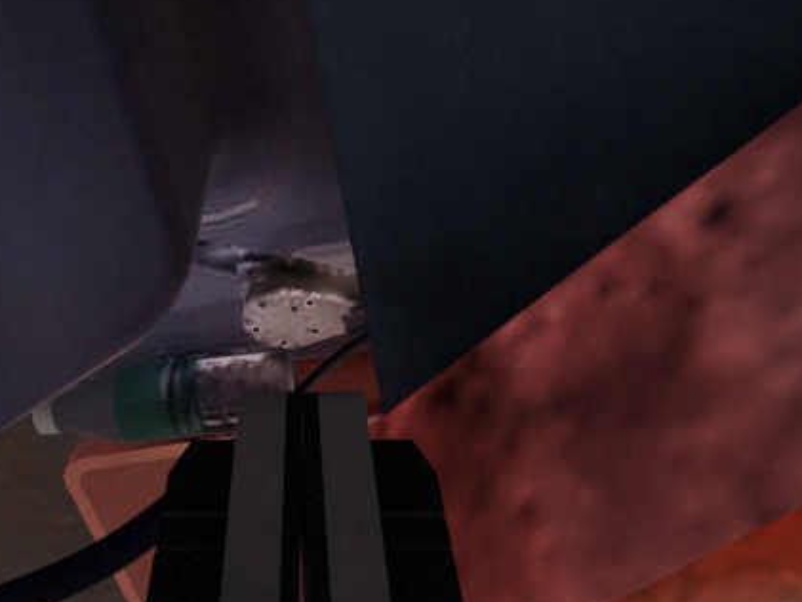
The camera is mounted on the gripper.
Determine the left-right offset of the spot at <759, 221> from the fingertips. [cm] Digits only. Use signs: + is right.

4.7

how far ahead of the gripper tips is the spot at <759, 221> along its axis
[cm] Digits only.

1.2

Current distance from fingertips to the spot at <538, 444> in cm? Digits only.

2.7

